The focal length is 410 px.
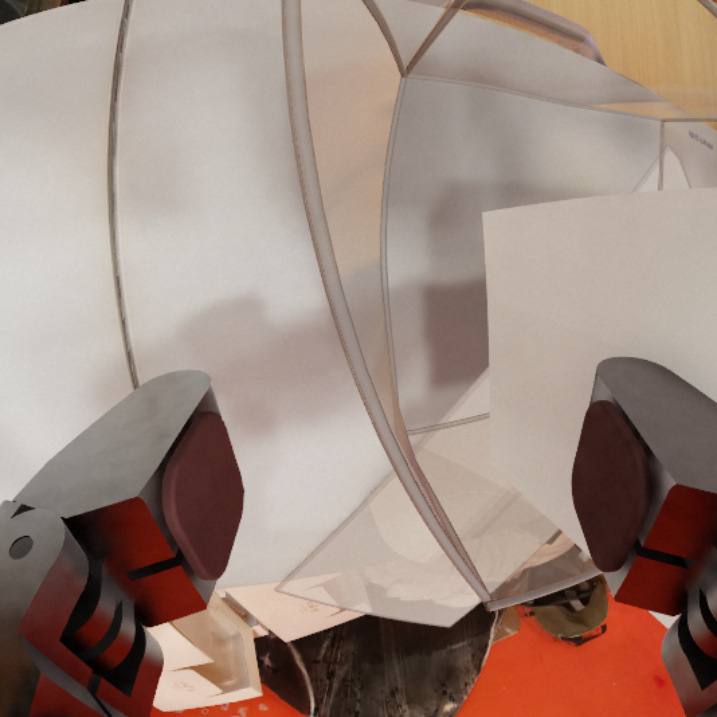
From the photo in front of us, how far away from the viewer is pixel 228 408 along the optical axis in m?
0.256

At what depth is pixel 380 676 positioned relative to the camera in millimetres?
777

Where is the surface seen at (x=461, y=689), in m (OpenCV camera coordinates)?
(0.228, 0.828, 0.756)

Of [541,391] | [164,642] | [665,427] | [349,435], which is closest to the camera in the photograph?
[665,427]

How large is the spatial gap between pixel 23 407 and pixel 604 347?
324mm

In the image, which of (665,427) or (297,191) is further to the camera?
(297,191)

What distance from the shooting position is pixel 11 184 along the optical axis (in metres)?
0.165

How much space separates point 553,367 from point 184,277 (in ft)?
0.645

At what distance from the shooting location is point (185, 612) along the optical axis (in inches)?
2.64

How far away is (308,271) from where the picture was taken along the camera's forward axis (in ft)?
0.775

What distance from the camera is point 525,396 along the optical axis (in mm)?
145

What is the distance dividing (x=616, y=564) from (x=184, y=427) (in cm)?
8.6

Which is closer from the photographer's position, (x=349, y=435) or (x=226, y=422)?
(x=226, y=422)

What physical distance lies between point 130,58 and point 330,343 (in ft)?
0.708

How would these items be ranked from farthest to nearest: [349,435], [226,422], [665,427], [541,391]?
[349,435]
[226,422]
[541,391]
[665,427]

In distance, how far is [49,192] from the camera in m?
0.176

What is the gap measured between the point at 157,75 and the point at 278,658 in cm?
107.2

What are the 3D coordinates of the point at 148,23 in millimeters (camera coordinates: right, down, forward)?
(-125, -185, 153)

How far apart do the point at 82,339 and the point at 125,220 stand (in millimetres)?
77

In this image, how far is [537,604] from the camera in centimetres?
92.3

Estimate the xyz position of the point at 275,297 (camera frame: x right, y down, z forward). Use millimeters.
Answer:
(-49, -36, 237)

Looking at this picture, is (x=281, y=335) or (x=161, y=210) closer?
(x=161, y=210)

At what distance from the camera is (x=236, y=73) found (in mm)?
180
